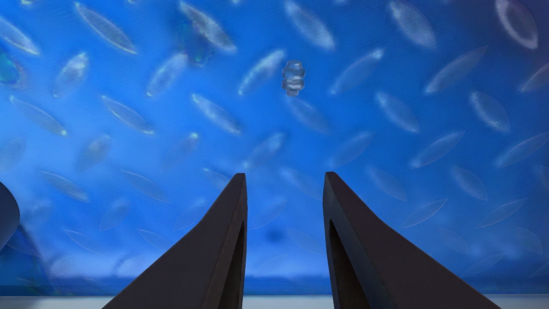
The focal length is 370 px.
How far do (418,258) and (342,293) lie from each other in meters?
0.04

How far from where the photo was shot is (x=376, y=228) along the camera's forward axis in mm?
79

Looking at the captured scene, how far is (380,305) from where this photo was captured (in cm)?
6.4

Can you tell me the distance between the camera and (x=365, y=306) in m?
0.10

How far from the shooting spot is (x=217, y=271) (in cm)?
6.9

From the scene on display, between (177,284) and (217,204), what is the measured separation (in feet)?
0.10

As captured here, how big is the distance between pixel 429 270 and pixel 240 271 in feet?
0.18

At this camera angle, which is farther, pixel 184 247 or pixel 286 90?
pixel 286 90

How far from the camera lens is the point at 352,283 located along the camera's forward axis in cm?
10.1

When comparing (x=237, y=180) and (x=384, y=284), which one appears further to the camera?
(x=237, y=180)

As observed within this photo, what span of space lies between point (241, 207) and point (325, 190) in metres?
0.03

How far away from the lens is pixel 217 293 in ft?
0.23

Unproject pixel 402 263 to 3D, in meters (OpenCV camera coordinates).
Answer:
(0.023, 0.020, 0.067)

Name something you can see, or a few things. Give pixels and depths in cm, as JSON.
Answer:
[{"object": "small bolt", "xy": [293, 67], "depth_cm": 16.3}]

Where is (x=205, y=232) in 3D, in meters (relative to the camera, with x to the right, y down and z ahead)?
(-0.015, 0.017, 0.079)

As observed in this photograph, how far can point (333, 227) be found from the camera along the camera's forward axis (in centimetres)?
10.8

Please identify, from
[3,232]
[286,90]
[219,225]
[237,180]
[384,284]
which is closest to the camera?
[384,284]

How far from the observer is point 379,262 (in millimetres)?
67
